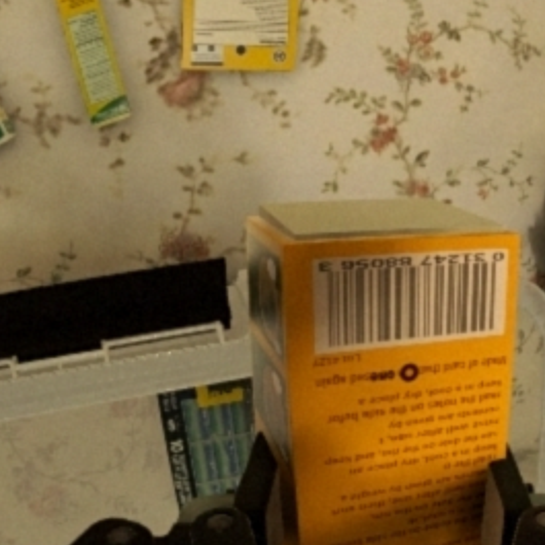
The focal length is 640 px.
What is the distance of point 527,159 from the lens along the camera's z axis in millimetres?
498

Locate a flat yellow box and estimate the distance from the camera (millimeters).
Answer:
[216, 3], 408 millimeters

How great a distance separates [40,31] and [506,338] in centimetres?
38.2

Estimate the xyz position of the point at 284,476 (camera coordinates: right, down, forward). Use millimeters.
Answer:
(2, 44, 132)

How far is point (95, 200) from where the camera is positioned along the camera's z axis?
0.433 m

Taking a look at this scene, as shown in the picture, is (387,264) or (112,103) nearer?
(387,264)

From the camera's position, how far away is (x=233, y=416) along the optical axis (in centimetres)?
47.7

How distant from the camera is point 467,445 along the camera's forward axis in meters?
0.128

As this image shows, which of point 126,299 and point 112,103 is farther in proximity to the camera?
point 112,103

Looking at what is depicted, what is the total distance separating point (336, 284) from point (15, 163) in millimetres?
359

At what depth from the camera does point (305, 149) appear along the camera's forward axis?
0.455m

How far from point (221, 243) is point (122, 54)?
0.153 m

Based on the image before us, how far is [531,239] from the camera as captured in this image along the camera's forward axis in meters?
0.517

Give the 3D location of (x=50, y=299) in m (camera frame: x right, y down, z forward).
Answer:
(-0.076, 0.008, 0.208)

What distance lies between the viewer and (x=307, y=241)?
11.5 cm

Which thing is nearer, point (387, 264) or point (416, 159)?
point (387, 264)

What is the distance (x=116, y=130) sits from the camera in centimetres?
42.6

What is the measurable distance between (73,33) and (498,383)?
1.141 ft
